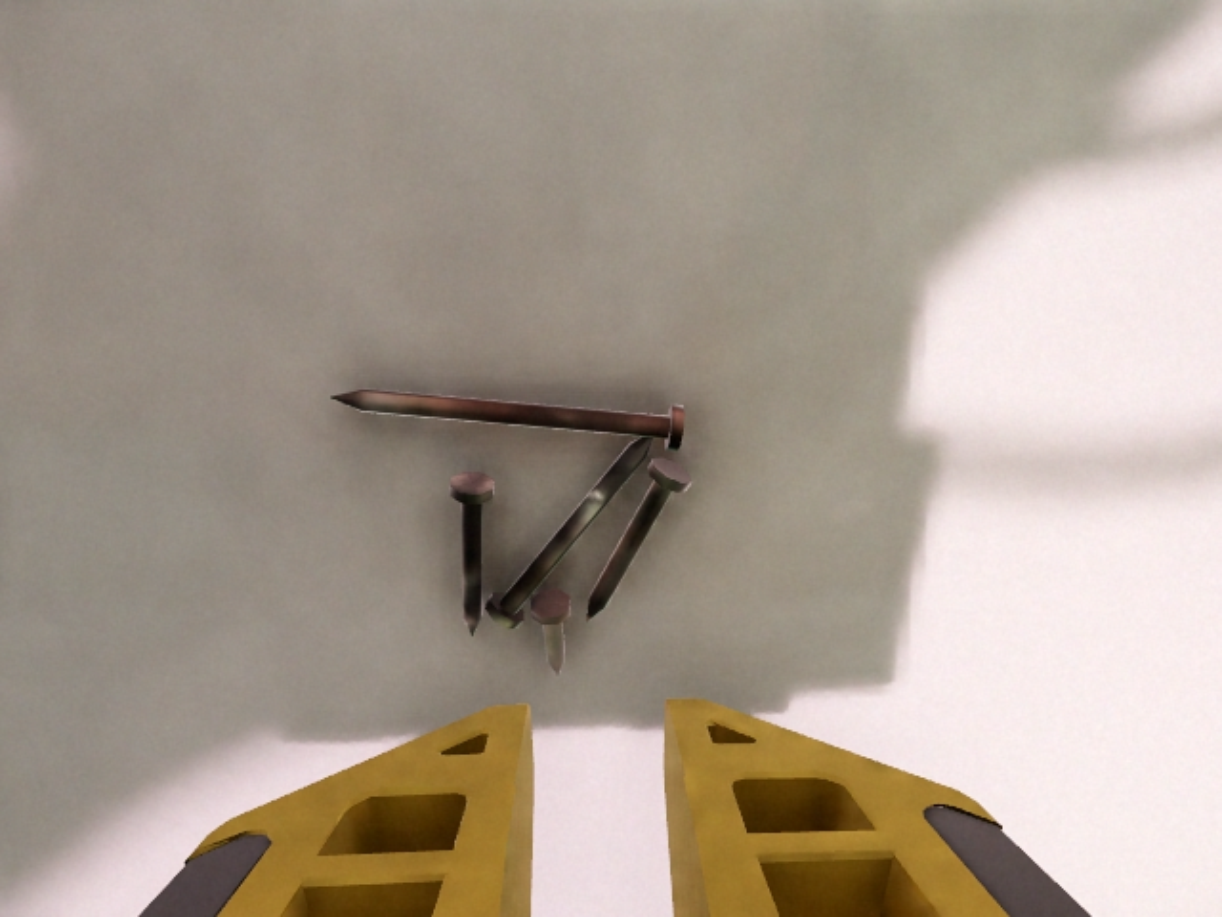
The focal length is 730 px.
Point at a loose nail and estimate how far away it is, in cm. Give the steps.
Location: (499, 413)
Edges: (357, 410), (683, 428)
Size in the image = √((683 − 357)² + (428 − 410)²) = 326 px
Actual size ≈ 4.1 cm
Distance from the camera = focal length × actual size ÷ size in the image = 730 × 4.1 ÷ 326 = 9.2 cm
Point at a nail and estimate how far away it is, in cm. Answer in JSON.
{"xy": [558, 604], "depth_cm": 10.3}
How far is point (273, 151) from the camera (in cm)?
8.1
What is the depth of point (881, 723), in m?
0.121
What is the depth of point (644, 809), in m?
0.126
